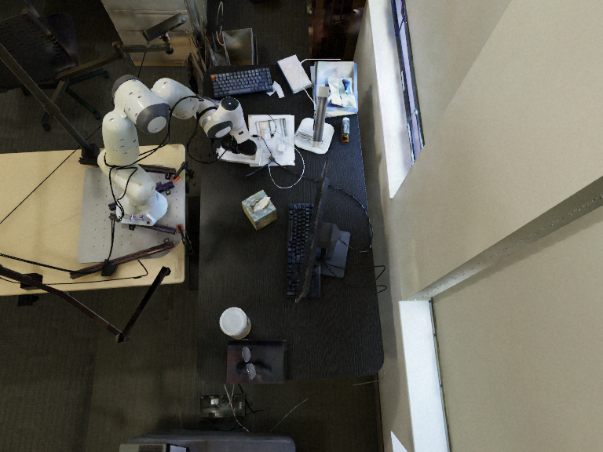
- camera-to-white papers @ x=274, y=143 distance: 215 centimeters.
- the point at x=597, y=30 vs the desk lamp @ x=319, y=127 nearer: The point at x=597, y=30.
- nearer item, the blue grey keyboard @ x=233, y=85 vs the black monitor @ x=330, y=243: The black monitor.
